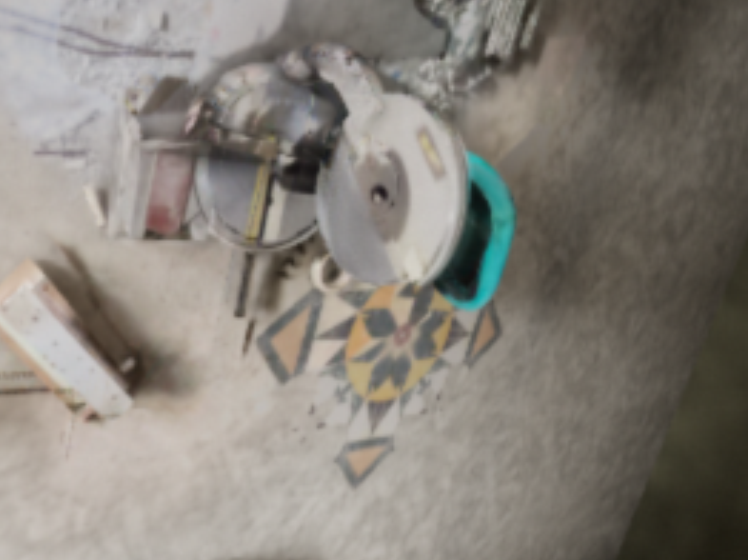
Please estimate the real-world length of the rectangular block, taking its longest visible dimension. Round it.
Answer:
about 0.29 m
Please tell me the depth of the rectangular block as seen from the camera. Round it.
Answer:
about 1.03 m
